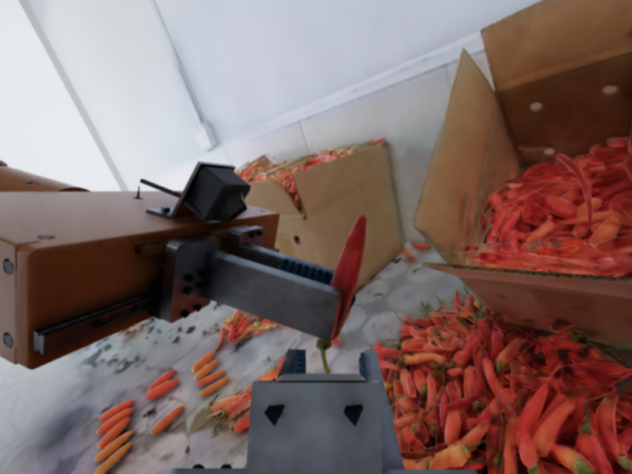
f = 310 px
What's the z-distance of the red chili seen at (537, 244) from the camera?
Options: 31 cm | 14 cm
31 cm
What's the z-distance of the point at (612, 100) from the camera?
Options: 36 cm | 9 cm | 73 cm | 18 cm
36 cm
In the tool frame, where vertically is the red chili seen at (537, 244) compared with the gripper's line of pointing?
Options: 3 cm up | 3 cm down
3 cm up
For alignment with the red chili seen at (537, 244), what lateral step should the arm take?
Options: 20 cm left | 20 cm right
20 cm right
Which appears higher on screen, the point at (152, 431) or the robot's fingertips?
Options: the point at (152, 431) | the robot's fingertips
the robot's fingertips
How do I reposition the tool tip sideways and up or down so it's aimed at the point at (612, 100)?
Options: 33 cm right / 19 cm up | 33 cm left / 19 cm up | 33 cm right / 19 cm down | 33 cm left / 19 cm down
33 cm right / 19 cm up
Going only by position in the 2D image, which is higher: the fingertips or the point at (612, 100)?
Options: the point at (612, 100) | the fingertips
the point at (612, 100)
